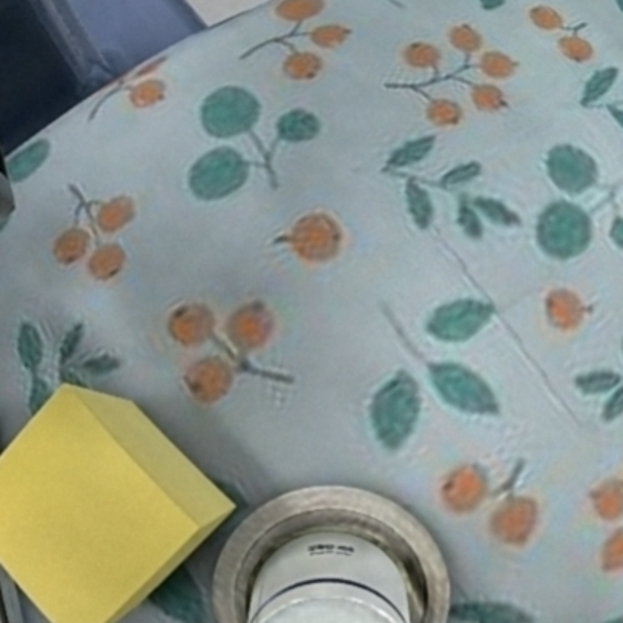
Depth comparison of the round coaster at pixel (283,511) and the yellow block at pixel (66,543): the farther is the round coaster.
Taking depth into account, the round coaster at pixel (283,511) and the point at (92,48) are 19.3 inches apart.
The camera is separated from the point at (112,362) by 9.8 inches.
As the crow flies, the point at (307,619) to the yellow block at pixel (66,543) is 3.4 inches.
